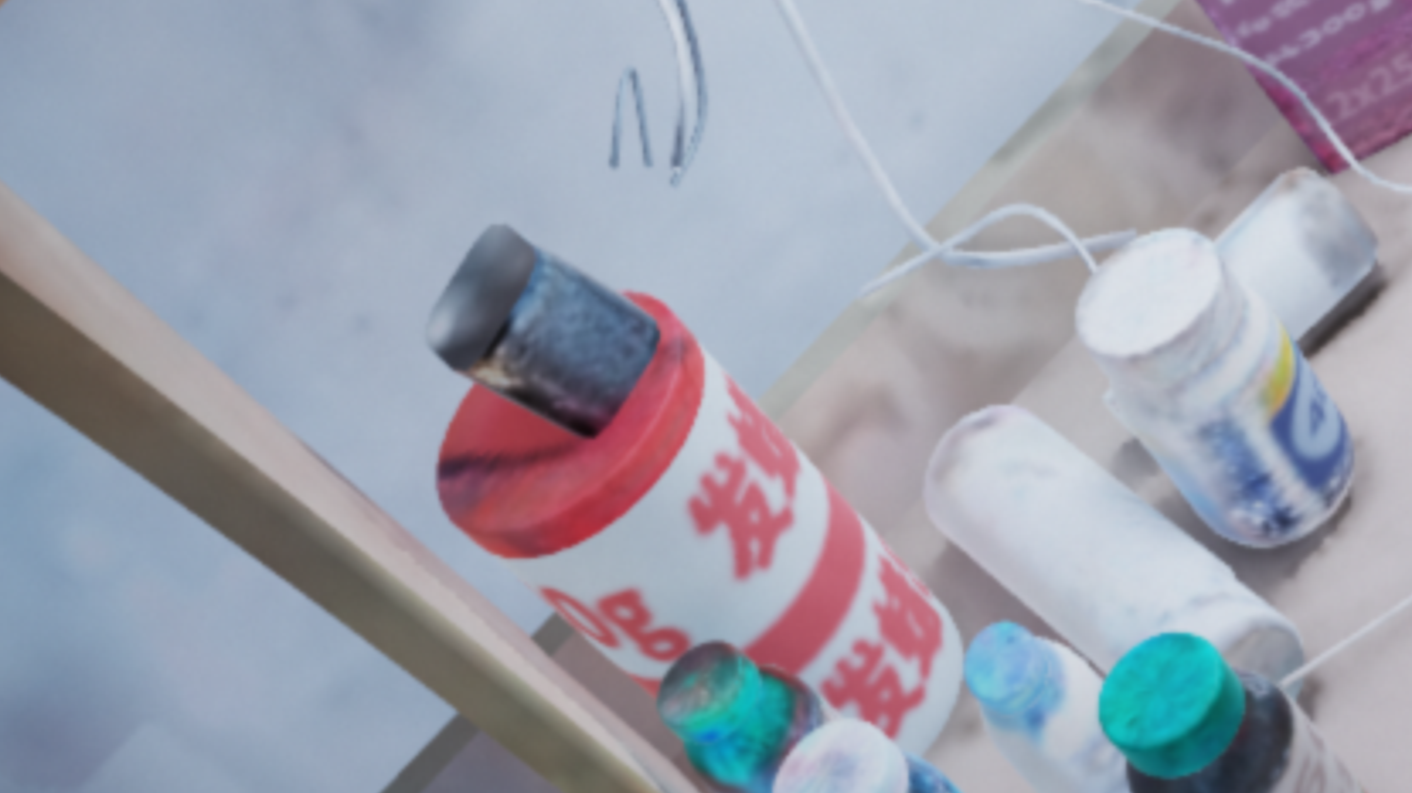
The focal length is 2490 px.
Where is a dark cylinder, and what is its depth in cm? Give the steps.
Location: (552, 308)
Endpoints: (449, 279), (632, 388)
Span in the image = sqrt((632 - 449)^2 + (388 - 279)^2) = 213 px
True span: about 6.4 cm
Depth = focal length * true span / span in the image = 2490 * 6.4 / 213 = 74.8 cm
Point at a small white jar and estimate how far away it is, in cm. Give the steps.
Location: (1277, 423)
Endpoints: (1175, 482), (1320, 378)
Span in the image = sqrt((1320 - 1175)^2 + (482 - 378)^2) = 178 px
True span: about 5.8 cm
Depth = focal length * true span / span in the image = 2490 * 5.8 / 178 = 81.1 cm
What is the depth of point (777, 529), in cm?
80.0
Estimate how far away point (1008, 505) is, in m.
0.844
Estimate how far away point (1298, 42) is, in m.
0.881
